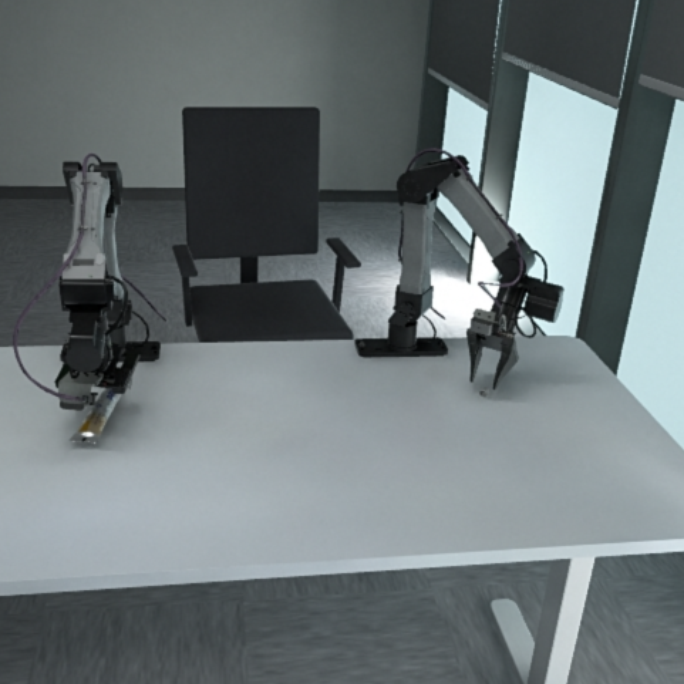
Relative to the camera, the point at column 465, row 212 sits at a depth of 1.65 m.
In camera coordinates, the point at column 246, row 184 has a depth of 2.71 m.
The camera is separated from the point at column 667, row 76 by 2.45 m.
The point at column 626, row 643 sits 2.15 m from the camera.
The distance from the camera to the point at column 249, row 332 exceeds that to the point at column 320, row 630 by 0.36 m.
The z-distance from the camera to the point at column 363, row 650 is 2.08 m.
